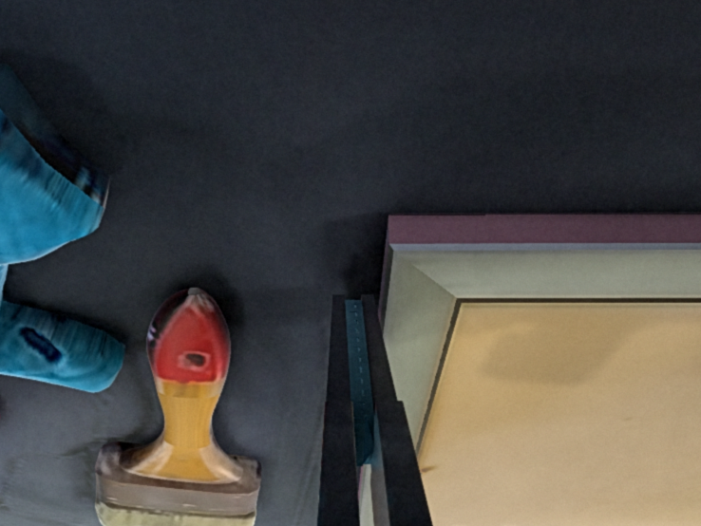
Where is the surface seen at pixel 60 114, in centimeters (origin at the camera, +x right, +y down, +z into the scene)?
(-6.6, -3.4, 12.1)

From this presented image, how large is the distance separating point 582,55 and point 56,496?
12.60 inches

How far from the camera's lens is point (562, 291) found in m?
0.147

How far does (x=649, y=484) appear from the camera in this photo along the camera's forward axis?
0.244 m

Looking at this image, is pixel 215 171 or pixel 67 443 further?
pixel 67 443

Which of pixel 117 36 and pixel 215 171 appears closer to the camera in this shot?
pixel 117 36

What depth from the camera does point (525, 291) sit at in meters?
0.146

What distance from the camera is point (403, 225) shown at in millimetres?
139

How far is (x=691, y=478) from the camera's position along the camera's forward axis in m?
0.239

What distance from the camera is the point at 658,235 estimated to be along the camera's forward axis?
13.8 centimetres

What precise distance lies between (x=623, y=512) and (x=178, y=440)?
8.61 inches

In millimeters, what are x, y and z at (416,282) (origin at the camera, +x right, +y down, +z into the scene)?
(17, 5, 142)

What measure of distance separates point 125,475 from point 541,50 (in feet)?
0.743

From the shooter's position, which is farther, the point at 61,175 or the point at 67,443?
the point at 67,443

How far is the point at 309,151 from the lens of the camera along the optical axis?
130 mm

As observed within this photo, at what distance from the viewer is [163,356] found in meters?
0.167

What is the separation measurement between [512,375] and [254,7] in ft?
0.433
